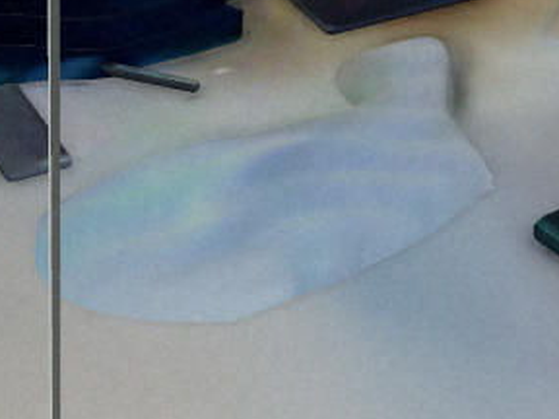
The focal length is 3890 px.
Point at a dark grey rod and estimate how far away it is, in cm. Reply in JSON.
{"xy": [138, 76], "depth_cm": 387.1}
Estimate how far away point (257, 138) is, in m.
3.768
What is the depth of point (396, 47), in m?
3.931
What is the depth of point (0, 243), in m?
3.613
